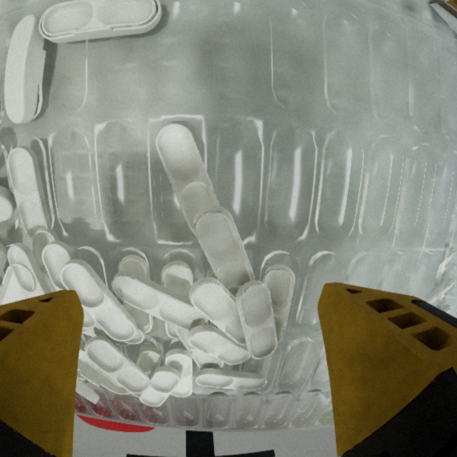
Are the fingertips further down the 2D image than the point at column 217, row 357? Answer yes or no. No.
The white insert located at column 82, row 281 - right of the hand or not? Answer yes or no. No.
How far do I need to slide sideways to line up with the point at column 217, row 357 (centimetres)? 1.4 centimetres to the right.
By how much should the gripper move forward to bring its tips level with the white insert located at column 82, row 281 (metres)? 0.041 metres.
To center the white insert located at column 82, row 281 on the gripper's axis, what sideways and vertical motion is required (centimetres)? 6.7 centimetres to the left, 2.9 centimetres down.
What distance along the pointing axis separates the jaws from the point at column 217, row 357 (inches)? 1.4 inches.
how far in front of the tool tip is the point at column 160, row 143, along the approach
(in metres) 0.071 metres.
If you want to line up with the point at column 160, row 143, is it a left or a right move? Left.
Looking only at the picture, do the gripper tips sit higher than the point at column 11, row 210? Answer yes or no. No.
